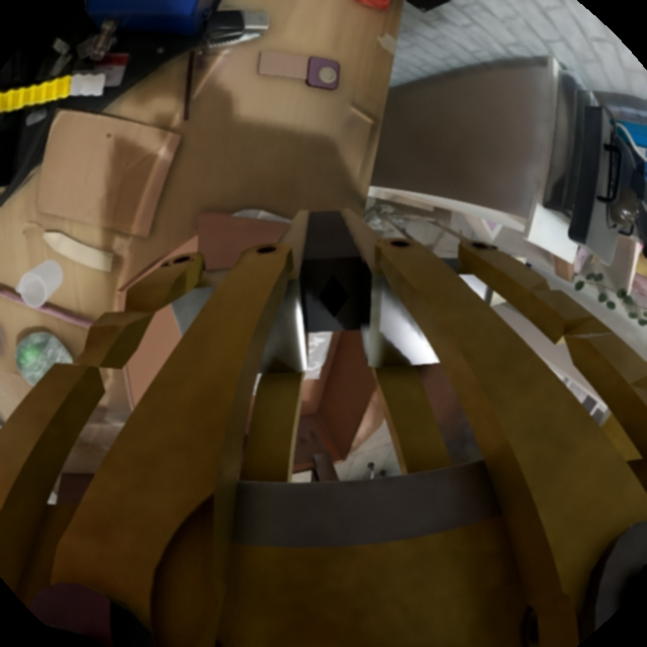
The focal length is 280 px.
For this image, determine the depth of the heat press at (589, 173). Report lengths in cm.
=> About 30.0cm
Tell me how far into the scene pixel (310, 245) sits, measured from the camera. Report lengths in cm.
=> About 7.3cm
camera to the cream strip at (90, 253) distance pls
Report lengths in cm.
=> About 20.5cm
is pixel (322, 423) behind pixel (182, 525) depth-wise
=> Yep
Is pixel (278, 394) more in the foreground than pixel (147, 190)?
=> Yep
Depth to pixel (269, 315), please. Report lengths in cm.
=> About 3.5cm
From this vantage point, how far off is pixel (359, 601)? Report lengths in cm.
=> About 1.1cm
